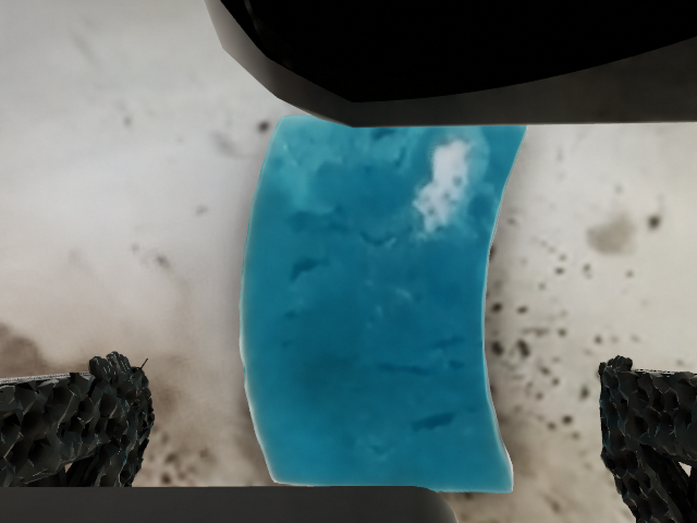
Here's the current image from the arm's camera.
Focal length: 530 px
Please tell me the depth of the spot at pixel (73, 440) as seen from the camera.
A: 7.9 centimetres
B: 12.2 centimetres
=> A
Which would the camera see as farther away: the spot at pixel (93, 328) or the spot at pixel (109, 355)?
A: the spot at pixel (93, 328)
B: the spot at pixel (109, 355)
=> A
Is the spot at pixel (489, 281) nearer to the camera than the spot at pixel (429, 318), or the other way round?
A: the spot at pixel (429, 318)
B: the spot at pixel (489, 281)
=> A
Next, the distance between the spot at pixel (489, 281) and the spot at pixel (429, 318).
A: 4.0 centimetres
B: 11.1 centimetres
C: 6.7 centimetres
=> A
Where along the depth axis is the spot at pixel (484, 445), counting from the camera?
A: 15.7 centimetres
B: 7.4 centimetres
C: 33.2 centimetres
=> A
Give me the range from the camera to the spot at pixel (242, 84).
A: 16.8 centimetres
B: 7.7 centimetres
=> A
